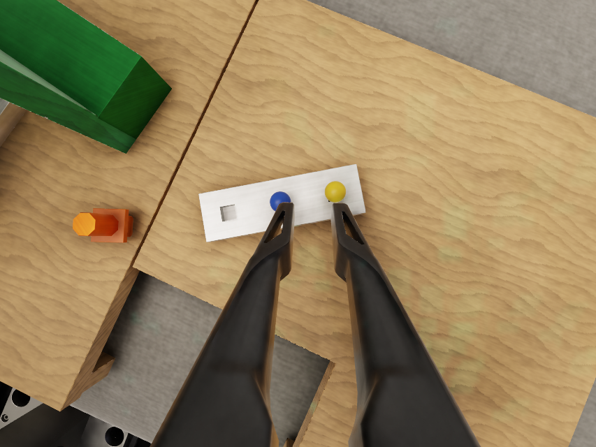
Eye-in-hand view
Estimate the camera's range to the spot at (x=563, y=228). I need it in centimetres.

Its depth is about 12 centimetres.

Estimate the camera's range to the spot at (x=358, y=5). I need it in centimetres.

Its depth is about 15 centimetres.

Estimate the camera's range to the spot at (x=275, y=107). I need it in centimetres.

Its depth is about 13 centimetres.

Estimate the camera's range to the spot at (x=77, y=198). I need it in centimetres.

Its depth is about 13 centimetres.

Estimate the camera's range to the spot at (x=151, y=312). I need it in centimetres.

Its depth is about 15 centimetres.

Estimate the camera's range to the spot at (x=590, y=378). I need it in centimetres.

Its depth is about 11 centimetres.

